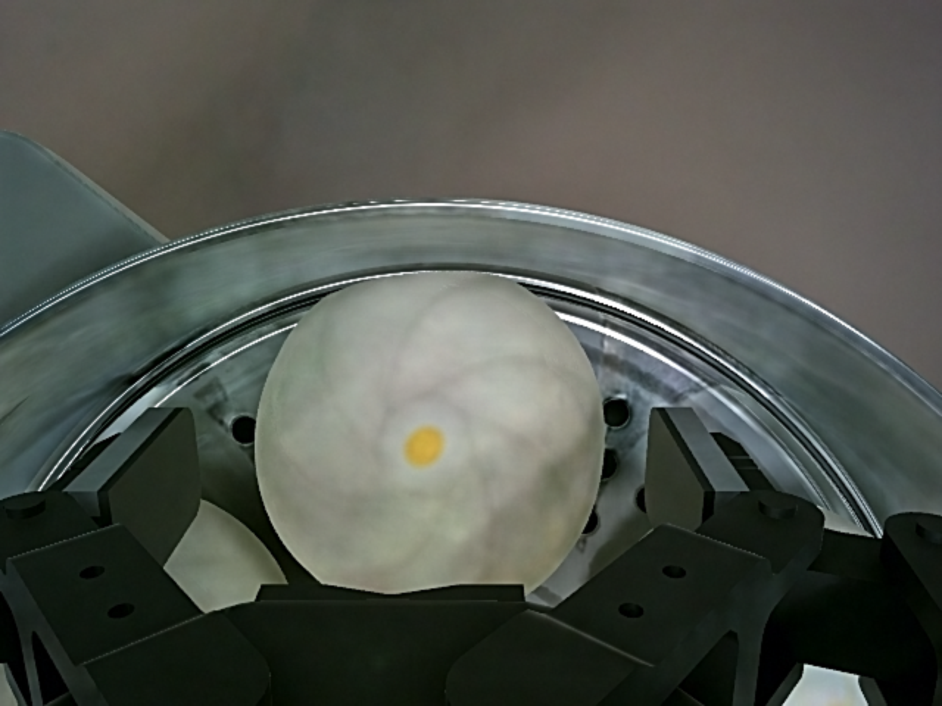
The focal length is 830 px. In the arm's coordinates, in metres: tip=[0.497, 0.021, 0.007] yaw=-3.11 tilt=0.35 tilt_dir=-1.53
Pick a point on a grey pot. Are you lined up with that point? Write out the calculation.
Grey pot: at (841, 486)
Going straight down, the gripper lands at: (434, 431)
Gap right in the image ≈ 0.100 m
Gap up in the image ≈ -0.013 m
Image right, in the arm's axes = (cos(yaw), sin(yaw)) = (cos(-3.11), sin(-3.11)) = (-1.000, -0.032)
Image up, in the arm's axes = (-sin(yaw), cos(yaw)) = (0.032, -1.000)
Move = gap right × image right + gap up × image up = 0.100 × (-1.000, -0.032) + (-0.013) × (0.032, -1.000) = (-0.100, 0.010) m
New position = tip + move = (0.497, 0.021) + (-0.100, 0.010) = (0.397, 0.031) m
Length of the move = √((-0.100)² + 0.010²) = 0.100 m
Lined up (within 0.02 m)? 0.100 ≥ 0.02, so no
